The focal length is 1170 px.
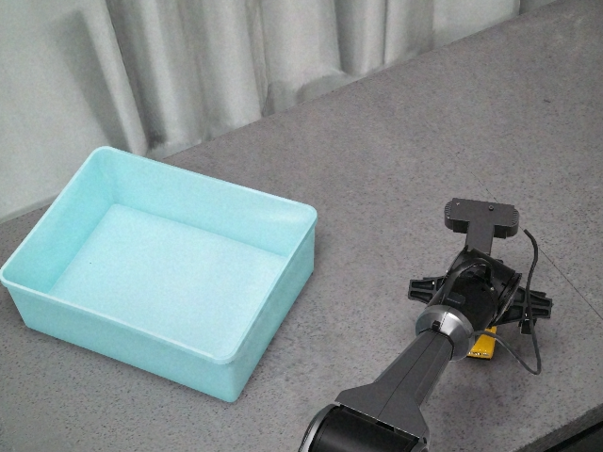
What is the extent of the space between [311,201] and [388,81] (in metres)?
0.255

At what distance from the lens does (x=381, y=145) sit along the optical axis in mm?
1617

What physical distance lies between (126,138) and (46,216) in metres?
0.212

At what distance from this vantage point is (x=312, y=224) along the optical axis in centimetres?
139.5

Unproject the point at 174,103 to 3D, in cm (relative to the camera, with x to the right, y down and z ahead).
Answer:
(-17.3, -16.8, 159.7)

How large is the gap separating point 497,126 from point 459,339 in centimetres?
63.1

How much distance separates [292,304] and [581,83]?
0.556 m

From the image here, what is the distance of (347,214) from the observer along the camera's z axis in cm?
153.8

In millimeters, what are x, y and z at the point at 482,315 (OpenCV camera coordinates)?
(168, 83, 1081)

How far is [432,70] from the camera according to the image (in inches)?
67.33

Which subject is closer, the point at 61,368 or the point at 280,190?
the point at 61,368

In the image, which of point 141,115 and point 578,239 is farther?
point 141,115

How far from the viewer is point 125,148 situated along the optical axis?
1.611 m

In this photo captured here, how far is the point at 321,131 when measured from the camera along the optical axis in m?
1.643

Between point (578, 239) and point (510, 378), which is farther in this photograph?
point (578, 239)

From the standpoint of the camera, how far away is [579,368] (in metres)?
1.356

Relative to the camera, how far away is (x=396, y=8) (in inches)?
65.85
